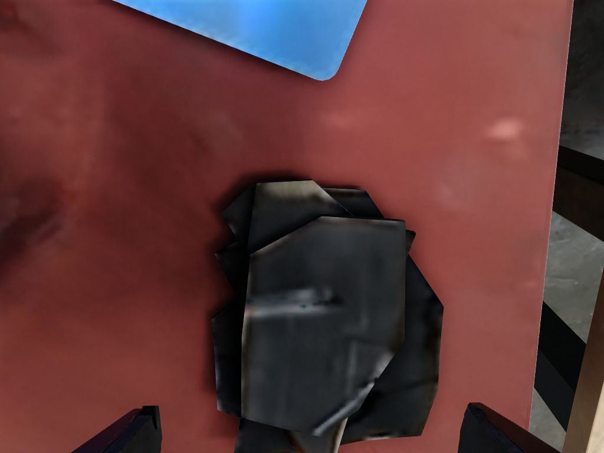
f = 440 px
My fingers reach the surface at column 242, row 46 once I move 0.6 inches left, 3.0 inches up and 1.6 inches forward.
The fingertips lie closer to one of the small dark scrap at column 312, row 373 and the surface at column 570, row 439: the small dark scrap at column 312, row 373.
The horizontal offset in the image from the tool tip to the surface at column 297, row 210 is 0.1 inches left.
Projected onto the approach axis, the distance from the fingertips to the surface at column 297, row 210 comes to 2.0 inches.
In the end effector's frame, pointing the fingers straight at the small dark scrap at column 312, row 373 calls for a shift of 0.1 inches right and 0.9 inches down.
